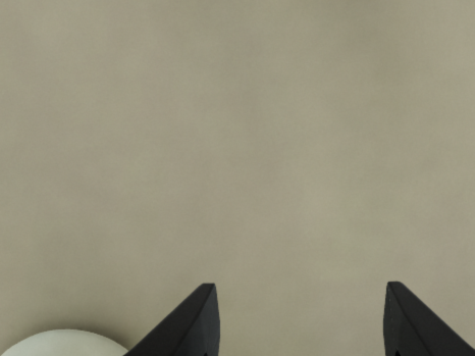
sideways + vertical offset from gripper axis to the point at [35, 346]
It's 16.5 cm to the left and 16.4 cm down.
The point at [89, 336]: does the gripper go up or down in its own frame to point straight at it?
You'd move down.
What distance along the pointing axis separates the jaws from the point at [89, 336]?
About 16.0 cm, forward only.
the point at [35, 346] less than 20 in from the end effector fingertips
yes
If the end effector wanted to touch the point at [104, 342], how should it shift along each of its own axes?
Measured from the fingertips in the tool frame, the point at [104, 342] lies 13.0 cm to the left, 17.5 cm down and 15.9 cm forward.
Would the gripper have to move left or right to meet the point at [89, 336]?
The point at [89, 336]? left.
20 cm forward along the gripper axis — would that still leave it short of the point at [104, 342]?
no
